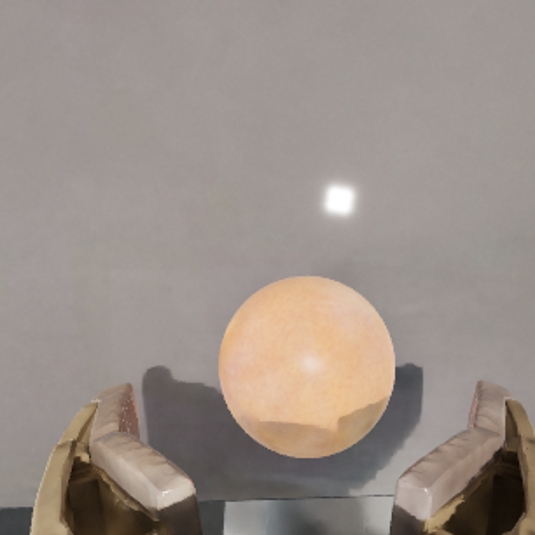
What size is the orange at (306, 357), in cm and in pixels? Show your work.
Real span ≈ 7.8 cm
Opposite edges: (306, 276), (306, 457)
Span in the image = 457 − 276 = 181 px
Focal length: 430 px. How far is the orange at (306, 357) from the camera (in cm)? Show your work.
Distance = focal length × real span ÷ span in the image = 430 × 7.8 ÷ 181 = 18.5 cm
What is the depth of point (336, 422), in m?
0.174
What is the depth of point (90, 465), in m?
0.121
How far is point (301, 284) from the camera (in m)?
0.197
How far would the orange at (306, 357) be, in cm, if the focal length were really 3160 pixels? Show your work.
Distance = focal length × real span ÷ span in the image = 3160 × 7.8 ÷ 181 = 136.2 cm
